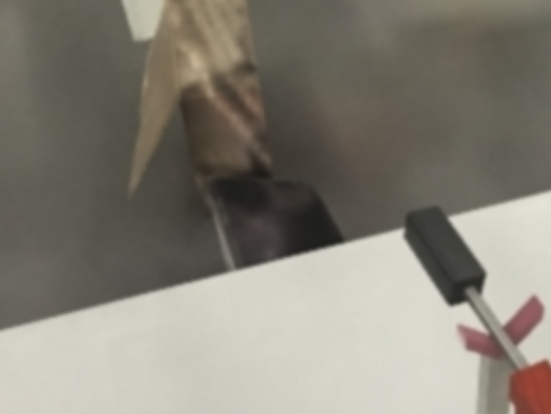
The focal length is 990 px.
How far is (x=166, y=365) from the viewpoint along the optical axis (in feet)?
1.895

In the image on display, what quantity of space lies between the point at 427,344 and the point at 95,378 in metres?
0.189

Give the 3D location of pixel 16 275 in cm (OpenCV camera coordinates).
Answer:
(-42.0, 11.2, 168.8)

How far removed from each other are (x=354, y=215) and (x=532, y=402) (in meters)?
1.359

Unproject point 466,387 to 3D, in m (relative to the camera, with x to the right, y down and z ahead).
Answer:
(0.106, 0.100, 0.542)

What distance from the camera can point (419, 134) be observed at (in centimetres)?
184.1

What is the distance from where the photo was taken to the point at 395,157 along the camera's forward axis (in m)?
1.801

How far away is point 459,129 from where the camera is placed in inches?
72.37

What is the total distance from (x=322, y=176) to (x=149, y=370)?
4.020 ft

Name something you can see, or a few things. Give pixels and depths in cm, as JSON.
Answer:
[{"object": "metal rod", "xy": [442, 254], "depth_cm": 40.0}]

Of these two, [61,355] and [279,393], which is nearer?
[279,393]

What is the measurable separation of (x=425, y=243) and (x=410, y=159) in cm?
140.0

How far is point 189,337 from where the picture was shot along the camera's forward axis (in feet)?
1.937

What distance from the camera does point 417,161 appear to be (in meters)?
1.787

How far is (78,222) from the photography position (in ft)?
5.788

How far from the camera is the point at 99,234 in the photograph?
5.696ft
